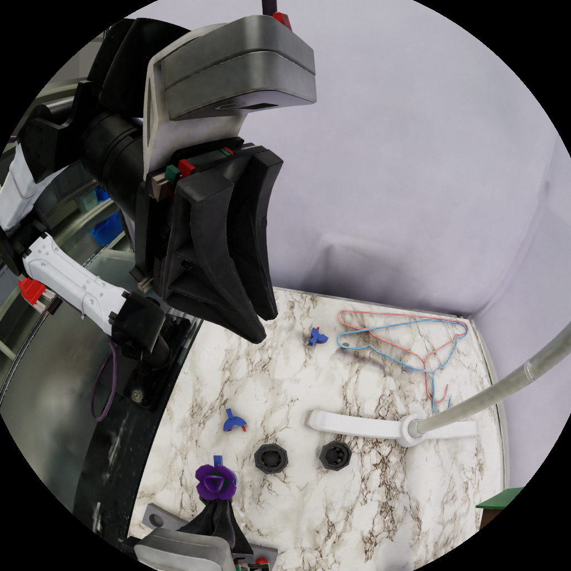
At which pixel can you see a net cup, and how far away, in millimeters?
(272, 458), 253 millimeters

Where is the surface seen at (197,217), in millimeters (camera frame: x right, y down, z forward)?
(-32, -25, 71)

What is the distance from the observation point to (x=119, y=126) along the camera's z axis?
3.25 inches

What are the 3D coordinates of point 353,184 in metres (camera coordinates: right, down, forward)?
(0.130, -0.191, 0.365)

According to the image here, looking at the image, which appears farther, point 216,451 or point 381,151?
point 381,151

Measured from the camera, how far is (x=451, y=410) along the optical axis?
0.622 feet

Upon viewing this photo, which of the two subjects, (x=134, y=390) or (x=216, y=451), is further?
(x=134, y=390)

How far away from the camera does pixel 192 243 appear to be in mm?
99

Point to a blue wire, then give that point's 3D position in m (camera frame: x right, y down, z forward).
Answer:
(364,347), at (0.157, 0.122, 0.395)

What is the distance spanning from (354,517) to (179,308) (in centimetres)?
38.4

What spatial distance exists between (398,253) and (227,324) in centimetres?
42.7

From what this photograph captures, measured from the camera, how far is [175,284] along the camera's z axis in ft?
0.41

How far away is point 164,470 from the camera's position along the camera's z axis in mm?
213

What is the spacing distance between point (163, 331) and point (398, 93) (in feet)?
2.07

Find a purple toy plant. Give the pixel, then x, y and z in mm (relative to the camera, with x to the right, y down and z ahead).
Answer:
(211, 483), at (-77, 204, 146)

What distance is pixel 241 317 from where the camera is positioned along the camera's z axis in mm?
143

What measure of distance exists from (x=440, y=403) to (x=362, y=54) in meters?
0.66

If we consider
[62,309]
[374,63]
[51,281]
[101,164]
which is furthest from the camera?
[62,309]

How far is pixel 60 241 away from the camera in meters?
0.90

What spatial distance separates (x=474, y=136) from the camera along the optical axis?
0.22 m
